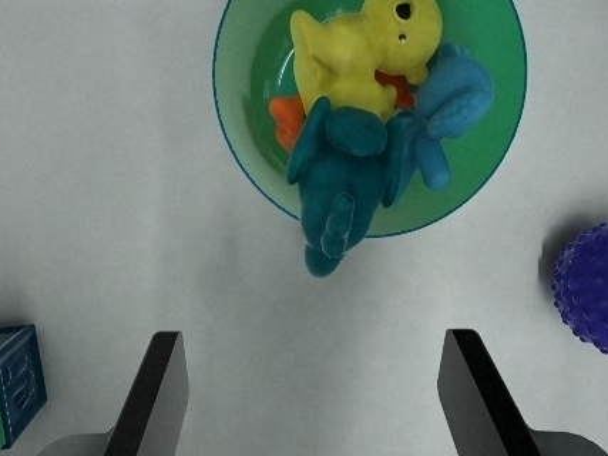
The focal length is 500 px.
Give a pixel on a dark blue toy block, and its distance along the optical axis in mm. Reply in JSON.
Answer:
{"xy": [14, 374], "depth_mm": 285}

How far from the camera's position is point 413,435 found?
355mm

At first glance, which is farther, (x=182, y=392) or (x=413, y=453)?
(x=413, y=453)

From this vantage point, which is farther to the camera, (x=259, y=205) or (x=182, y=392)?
(x=259, y=205)

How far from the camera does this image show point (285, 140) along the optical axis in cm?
28.9

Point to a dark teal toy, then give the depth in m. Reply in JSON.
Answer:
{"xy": [352, 170], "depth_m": 0.216}

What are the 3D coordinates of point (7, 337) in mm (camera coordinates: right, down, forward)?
(-179, 66, 299)

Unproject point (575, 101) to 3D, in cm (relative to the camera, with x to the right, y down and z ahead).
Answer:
(18.2, -8.4, 33.5)

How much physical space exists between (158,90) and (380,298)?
197 mm

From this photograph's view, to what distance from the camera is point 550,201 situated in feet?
1.125

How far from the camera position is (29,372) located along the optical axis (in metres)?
0.303

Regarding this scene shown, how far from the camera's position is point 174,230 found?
317 mm

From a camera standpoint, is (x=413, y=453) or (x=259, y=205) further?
(x=413, y=453)

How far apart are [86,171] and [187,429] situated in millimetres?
183

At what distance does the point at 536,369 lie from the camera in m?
0.359

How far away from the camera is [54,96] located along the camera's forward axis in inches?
11.75

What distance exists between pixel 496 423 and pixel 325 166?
0.146 m

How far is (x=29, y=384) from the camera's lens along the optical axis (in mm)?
299

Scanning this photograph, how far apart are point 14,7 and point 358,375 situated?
0.315m
